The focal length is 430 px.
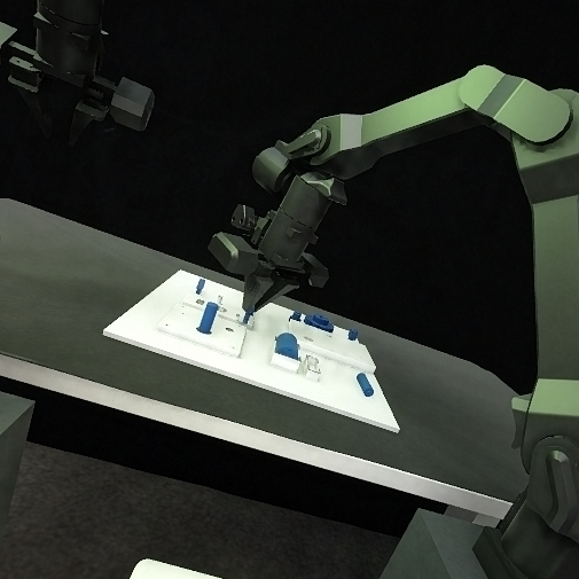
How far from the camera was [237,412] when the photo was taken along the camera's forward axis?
45.0 centimetres

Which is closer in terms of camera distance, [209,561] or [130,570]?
[130,570]

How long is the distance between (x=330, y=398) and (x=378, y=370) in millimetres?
226

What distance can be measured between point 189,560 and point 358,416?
1.029m

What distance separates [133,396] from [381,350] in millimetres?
579

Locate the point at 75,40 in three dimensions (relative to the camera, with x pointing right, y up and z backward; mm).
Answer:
(-215, 248, -457)

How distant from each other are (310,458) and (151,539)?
1.089 m

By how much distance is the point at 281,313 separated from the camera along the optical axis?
2.780 ft

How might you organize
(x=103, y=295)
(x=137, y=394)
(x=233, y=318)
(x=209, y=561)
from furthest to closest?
(x=209, y=561), (x=233, y=318), (x=103, y=295), (x=137, y=394)

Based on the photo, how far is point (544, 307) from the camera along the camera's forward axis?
345 mm

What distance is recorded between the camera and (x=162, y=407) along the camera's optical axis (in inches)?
16.77

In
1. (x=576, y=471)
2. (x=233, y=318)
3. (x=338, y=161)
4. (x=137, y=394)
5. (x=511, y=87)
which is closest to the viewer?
(x=576, y=471)

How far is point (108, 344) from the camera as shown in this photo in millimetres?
490

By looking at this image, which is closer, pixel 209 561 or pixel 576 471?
pixel 576 471

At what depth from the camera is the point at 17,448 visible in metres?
0.353

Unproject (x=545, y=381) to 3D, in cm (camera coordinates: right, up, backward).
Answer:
(20.6, -7.4, -33.6)

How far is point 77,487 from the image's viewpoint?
4.434 feet

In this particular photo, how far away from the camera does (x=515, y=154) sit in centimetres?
36.3

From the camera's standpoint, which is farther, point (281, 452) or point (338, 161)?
point (338, 161)

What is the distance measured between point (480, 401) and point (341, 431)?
0.438m

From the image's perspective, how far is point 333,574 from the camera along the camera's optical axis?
4.483 ft

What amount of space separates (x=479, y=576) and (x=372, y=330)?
69.2cm

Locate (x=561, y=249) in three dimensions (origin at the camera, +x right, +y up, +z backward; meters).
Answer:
(0.218, 0.032, -0.342)
